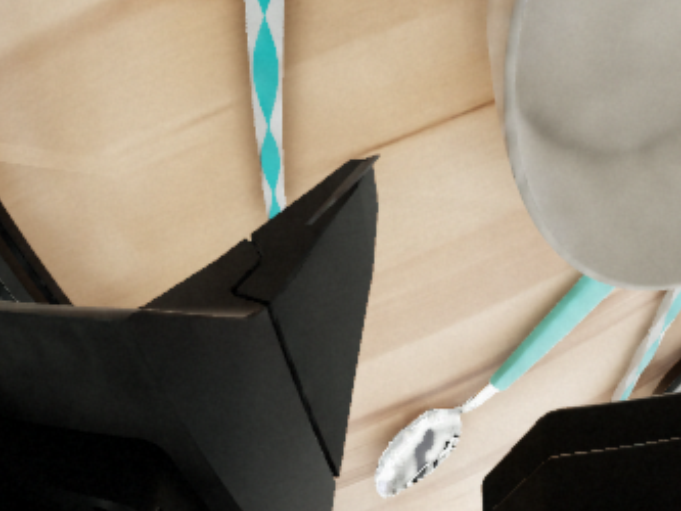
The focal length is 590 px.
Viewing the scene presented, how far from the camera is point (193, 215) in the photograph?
0.205 m

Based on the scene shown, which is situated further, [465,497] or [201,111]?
[465,497]

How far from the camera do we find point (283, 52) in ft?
0.581

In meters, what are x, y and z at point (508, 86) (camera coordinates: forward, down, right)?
(0.123, -0.037, 0.037)

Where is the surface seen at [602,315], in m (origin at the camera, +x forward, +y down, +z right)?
(0.277, 0.034, 0.130)

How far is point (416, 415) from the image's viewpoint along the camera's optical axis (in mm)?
289

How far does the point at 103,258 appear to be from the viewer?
208 mm

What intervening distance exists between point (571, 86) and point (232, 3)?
0.402 feet

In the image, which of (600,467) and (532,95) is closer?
(600,467)

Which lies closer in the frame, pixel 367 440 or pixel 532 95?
pixel 532 95

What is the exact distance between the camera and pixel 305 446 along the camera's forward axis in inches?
2.99

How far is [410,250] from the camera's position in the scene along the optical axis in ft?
0.753

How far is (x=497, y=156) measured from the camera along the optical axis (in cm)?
21.2

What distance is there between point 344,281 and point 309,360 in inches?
0.69

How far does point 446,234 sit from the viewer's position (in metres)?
0.228

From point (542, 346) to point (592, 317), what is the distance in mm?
36
